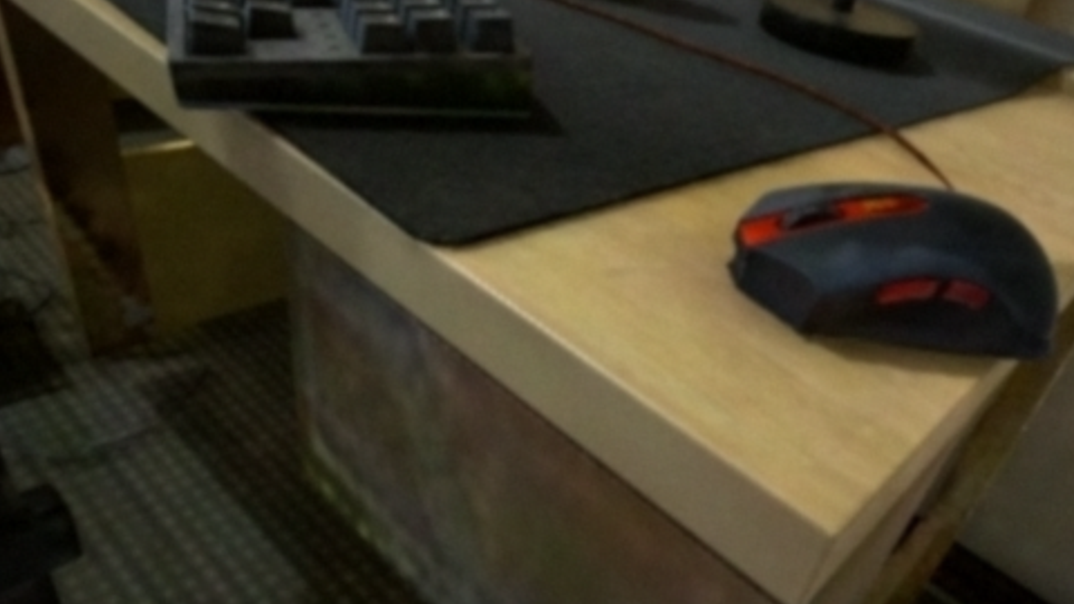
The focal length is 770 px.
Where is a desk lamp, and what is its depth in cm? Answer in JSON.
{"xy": [804, 25], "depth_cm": 52.9}
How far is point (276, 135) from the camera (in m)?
0.281
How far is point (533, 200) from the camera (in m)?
0.272
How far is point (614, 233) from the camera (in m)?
0.271
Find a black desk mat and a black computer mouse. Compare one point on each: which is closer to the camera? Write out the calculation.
Black desk mat: at (643, 135), depth ≈ 34.5 cm
Black computer mouse: at (831, 238), depth ≈ 23.7 cm
Comparison: 23.7 < 34.5
Closer: black computer mouse
